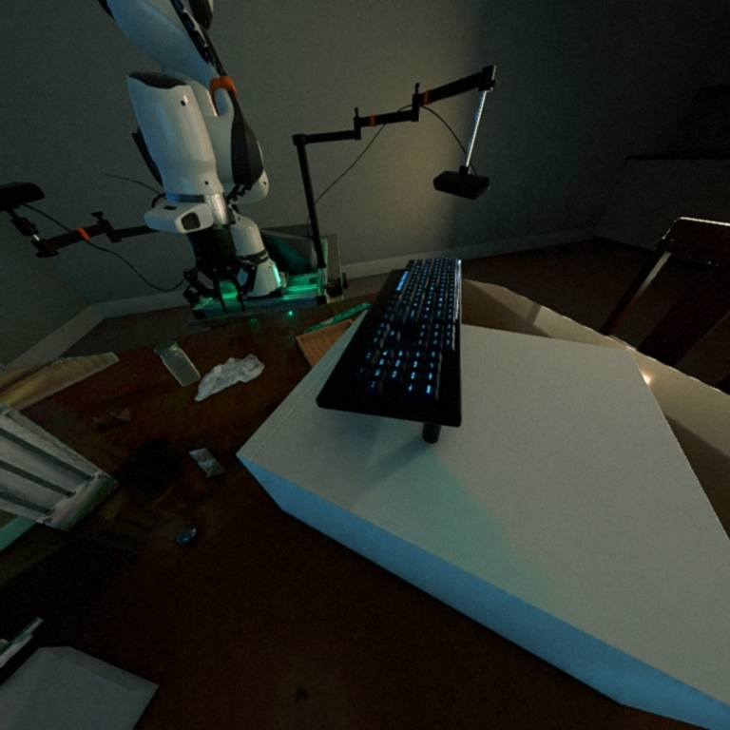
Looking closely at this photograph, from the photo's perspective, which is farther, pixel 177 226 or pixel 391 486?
pixel 177 226

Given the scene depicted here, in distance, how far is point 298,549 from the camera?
327 millimetres

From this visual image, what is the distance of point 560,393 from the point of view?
0.929 ft

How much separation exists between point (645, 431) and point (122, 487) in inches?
28.84

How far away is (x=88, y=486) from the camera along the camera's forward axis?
377mm

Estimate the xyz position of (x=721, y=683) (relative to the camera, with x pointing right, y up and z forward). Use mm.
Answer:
(192, -172, 129)

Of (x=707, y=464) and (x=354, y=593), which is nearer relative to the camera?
(x=354, y=593)

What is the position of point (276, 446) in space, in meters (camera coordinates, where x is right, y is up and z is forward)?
(-0.096, -0.087, 0.258)

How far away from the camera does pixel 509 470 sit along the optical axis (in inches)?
8.69

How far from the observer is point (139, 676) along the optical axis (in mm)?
255

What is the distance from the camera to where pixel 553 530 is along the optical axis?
0.185 metres

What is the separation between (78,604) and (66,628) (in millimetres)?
21

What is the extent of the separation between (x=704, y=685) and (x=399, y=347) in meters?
0.282

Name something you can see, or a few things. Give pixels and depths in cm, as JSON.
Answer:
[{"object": "bottle", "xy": [185, 376], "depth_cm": 58.3}, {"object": "black backlit keyboard", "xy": [396, 379], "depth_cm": 22.7}, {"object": "crumpled cloth", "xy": [251, 369], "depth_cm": 61.4}]

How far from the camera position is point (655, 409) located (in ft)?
0.845

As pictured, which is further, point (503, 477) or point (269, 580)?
point (269, 580)

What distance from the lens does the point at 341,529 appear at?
26.7 centimetres

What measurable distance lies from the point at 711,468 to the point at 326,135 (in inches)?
48.35
